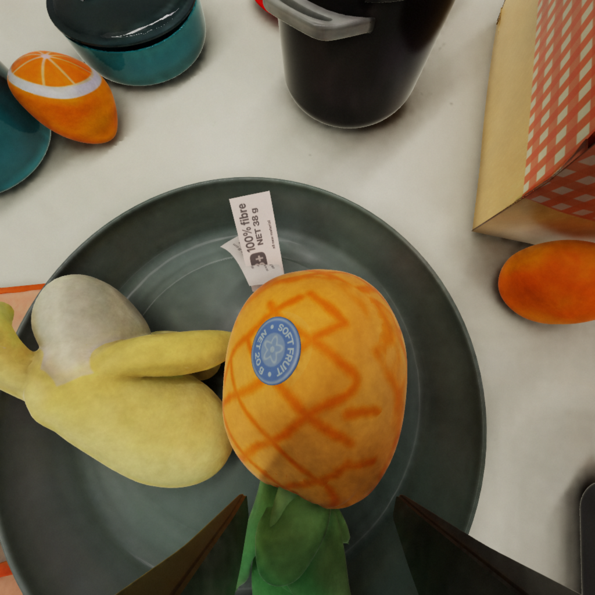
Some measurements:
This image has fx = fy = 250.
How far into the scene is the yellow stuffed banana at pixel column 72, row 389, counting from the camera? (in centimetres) Roughly 9.8 cm.
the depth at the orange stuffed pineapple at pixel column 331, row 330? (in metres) The camera is 0.082 m from the orange stuffed pineapple at pixel column 331, row 330.
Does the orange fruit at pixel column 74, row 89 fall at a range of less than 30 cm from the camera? Yep.
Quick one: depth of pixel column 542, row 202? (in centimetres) About 12.6 cm.
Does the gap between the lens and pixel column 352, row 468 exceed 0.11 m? Nope.
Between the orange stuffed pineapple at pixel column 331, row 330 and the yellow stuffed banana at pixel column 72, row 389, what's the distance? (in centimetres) About 10.6 cm apart.
